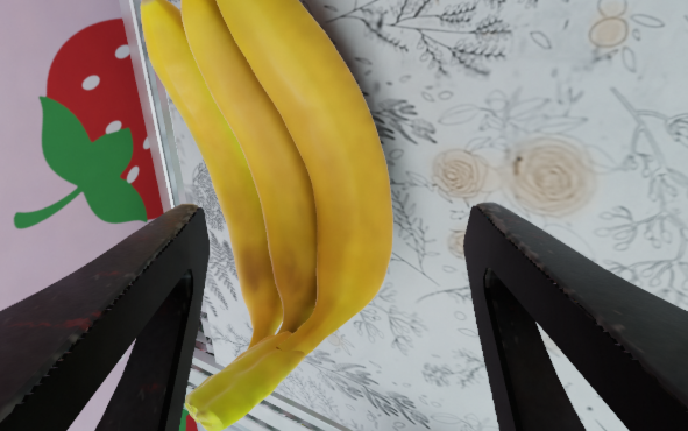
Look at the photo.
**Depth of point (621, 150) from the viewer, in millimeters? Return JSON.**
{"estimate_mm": 209}

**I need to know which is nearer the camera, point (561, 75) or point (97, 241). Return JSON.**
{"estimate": "point (561, 75)"}

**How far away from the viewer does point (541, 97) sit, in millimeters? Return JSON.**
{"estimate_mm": 215}

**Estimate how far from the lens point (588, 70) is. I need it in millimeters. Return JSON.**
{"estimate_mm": 202}

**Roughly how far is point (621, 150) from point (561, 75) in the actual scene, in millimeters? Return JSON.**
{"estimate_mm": 40}

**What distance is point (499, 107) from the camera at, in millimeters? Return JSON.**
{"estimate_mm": 226}

